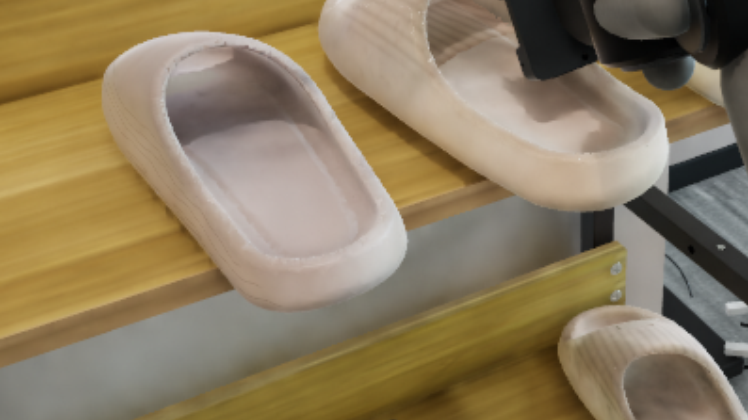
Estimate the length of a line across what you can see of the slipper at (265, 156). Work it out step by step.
True size ≈ 9.8 cm
Edge pixels: (184, 224), (329, 103)
Size in pixels = √((329 - 184)² + (224 - 103)²) = 189 px
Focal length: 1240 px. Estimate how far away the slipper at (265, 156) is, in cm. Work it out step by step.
Distance from the camera = focal length × true size / size in pixels = 1240 × 9.8 / 189 = 64.3 cm
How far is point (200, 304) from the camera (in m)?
0.974
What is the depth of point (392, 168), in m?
0.682
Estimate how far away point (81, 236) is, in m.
0.640
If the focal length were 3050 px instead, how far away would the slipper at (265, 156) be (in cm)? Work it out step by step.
Distance from the camera = focal length × true size / size in pixels = 3050 × 9.8 / 189 = 158.1 cm
